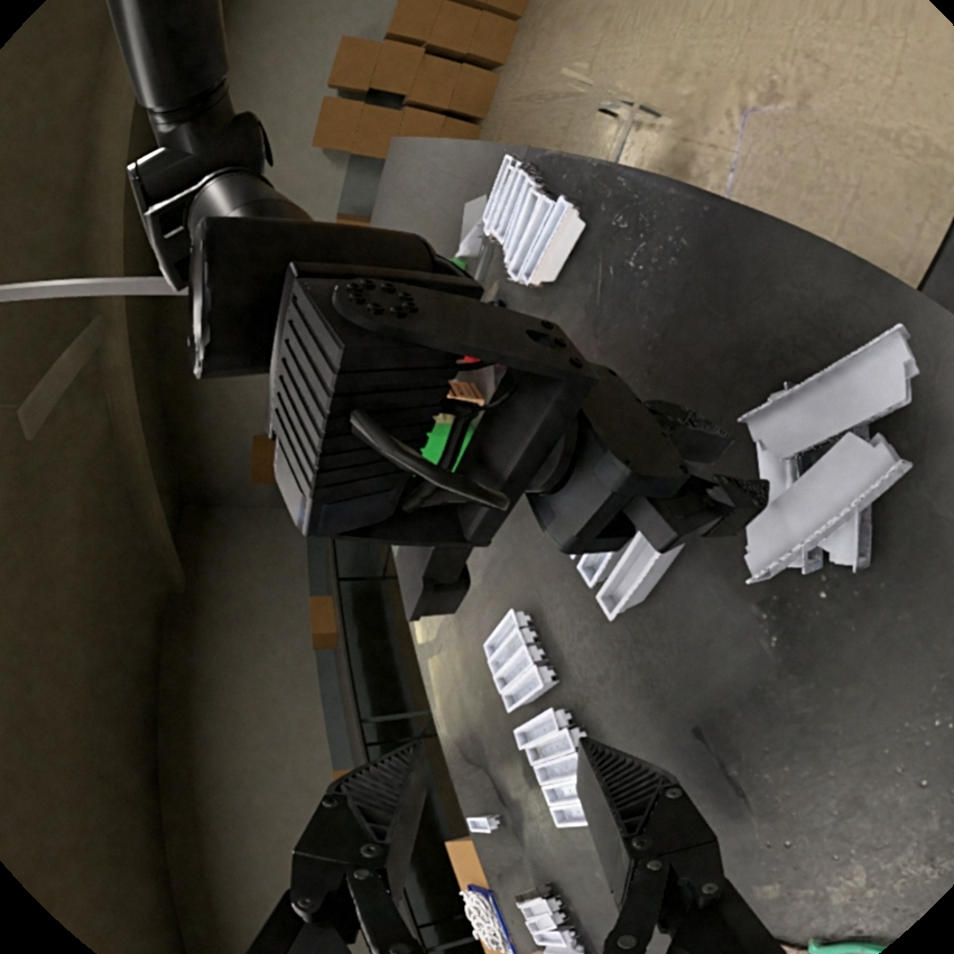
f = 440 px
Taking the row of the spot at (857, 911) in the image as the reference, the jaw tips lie above it.
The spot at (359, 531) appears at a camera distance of 17.3 cm.
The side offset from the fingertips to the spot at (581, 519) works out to 3.3 cm right.
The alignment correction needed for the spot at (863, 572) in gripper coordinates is 25.8 cm right and 4.9 cm up.
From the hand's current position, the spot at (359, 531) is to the left.
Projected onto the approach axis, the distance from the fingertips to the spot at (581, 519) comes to 1.7 cm.
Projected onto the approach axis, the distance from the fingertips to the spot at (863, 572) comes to 6.7 cm.
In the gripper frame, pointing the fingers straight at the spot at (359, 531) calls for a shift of 5.8 cm left and 9.3 cm up.
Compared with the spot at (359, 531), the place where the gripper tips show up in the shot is lower.
